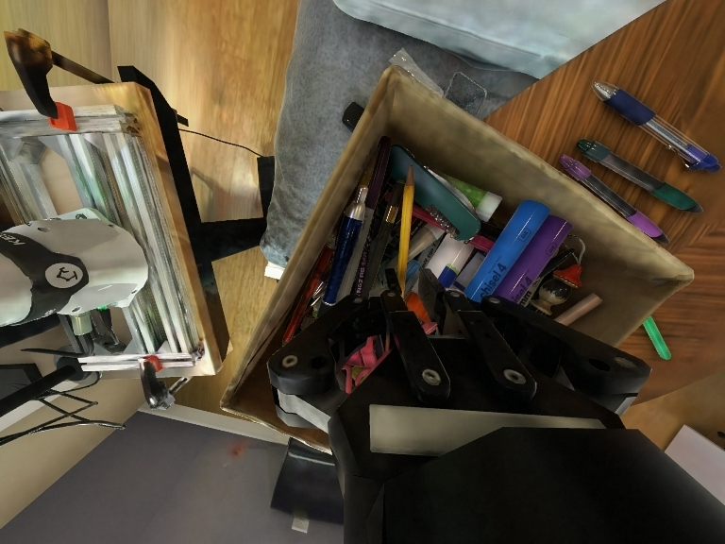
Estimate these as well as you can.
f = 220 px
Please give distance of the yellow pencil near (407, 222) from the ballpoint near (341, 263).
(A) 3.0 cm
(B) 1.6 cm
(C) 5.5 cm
C
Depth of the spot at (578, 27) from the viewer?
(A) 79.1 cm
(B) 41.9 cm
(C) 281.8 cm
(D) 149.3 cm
B
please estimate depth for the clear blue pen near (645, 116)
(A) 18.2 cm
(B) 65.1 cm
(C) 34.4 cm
A
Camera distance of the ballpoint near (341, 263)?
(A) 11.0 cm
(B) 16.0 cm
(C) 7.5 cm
B
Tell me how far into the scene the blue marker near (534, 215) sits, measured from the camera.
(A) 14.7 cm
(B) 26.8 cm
A
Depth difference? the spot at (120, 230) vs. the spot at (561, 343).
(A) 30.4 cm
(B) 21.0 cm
A
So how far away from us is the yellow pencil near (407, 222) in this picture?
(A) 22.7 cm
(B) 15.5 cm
B
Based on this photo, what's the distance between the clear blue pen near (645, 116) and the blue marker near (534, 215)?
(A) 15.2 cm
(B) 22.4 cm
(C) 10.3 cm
A
